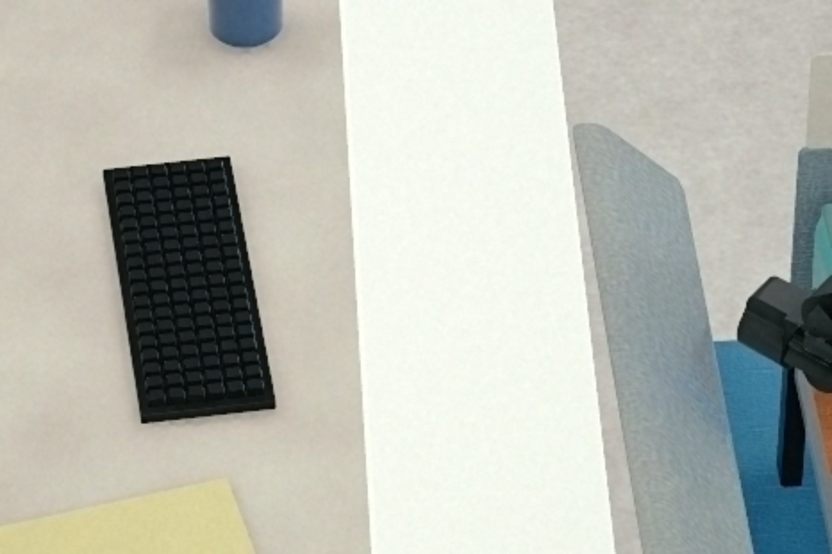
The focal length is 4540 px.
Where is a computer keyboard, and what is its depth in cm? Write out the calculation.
Position in the image: (200, 336)
Endpoints: (121, 299), (253, 279)
Span in pixels = √((253 - 121)² + (299 - 279)²) = 134 px
True span ≈ 13.1 cm
Distance from the camera = focal length · true span / span in pixels = 4540 · 13.1 / 134 = 443.8 cm
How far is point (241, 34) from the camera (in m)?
4.709
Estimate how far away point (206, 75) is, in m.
4.697
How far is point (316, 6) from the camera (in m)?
4.776
